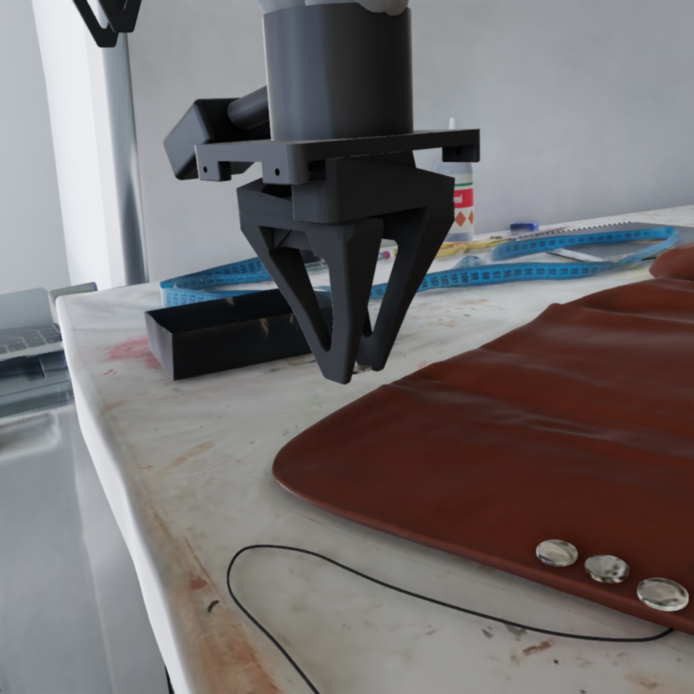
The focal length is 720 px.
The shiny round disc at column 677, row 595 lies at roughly 21.1 cm from the camera.
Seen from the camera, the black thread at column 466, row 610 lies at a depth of 22.3 cm.
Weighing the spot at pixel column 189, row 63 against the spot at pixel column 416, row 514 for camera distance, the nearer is the spot at pixel column 416, row 514.
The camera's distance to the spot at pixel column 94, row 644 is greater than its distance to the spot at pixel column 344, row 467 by 45.7 cm.
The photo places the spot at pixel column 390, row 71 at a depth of 26.3 cm.
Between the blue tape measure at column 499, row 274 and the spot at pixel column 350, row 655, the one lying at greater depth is the blue tape measure at column 499, row 274.
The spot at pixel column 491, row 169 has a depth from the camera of 93.2 cm.
